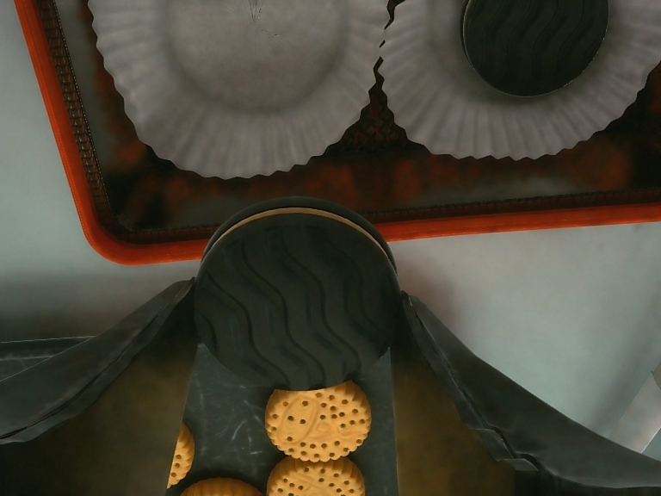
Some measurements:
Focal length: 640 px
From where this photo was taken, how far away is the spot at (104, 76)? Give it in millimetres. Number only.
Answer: 200
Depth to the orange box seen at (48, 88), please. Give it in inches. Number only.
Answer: 6.6
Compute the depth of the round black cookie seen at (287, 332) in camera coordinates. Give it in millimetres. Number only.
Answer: 143
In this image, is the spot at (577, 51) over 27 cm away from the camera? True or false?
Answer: false
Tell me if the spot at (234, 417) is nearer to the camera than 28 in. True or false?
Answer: true
